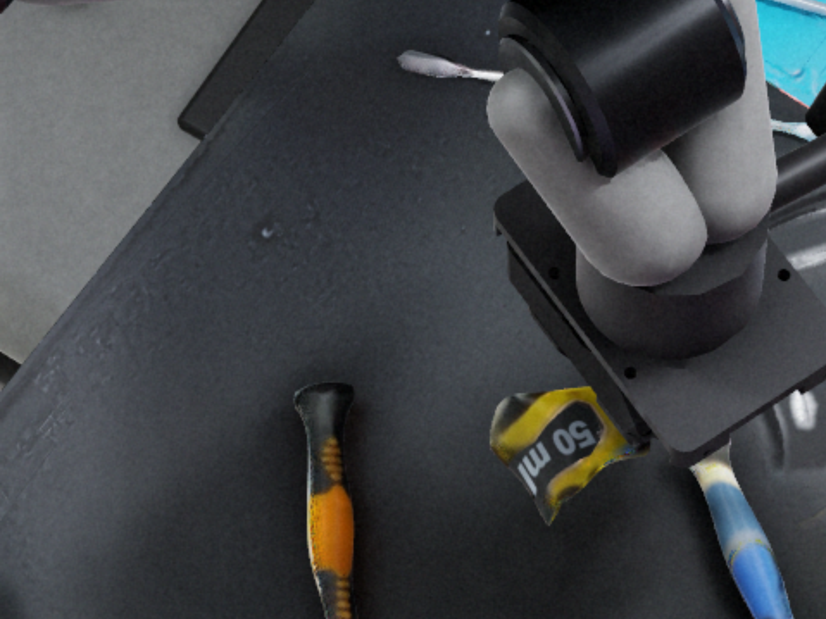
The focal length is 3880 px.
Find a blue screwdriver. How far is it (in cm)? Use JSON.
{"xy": [763, 587], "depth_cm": 126.5}
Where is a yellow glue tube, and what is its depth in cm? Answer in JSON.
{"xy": [580, 447], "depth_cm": 124.1}
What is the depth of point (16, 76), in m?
2.005
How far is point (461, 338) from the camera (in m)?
1.330
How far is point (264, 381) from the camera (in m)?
1.334
